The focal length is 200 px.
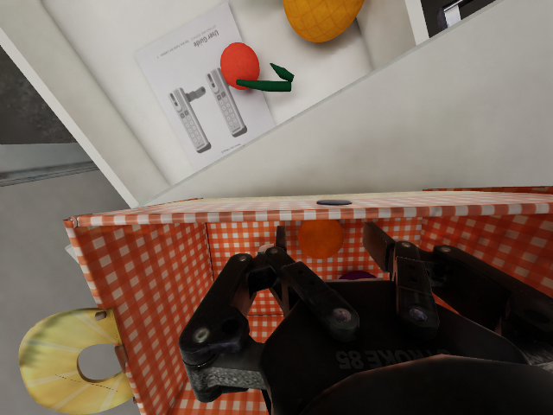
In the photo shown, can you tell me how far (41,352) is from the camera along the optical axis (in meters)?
0.101

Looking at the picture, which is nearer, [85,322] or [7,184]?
[85,322]

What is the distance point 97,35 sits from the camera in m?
0.282

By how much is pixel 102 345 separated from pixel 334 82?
1.576ft

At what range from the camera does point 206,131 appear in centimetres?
31.8

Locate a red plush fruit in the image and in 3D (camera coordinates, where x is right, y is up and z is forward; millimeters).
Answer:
(247, 67), at (-36, 175, 251)

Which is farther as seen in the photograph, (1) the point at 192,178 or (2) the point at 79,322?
(1) the point at 192,178

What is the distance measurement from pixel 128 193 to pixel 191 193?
0.133 meters

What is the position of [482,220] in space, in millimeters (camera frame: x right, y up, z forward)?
(145, -9, 141)

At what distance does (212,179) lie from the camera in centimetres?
18.3

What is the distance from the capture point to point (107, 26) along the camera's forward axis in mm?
279

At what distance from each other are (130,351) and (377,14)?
0.392 meters

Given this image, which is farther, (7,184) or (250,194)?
(7,184)

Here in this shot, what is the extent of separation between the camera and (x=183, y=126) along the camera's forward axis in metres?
0.316

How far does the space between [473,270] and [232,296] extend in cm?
11.1

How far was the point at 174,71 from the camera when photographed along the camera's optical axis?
292 mm

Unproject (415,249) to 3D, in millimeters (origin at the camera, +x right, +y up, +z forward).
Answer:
(77, -23, 111)

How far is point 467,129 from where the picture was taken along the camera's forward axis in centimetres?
16.5

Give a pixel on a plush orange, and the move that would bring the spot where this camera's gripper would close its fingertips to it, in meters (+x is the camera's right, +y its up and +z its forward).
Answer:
(320, 244), offset (-0.002, -0.010, -0.003)
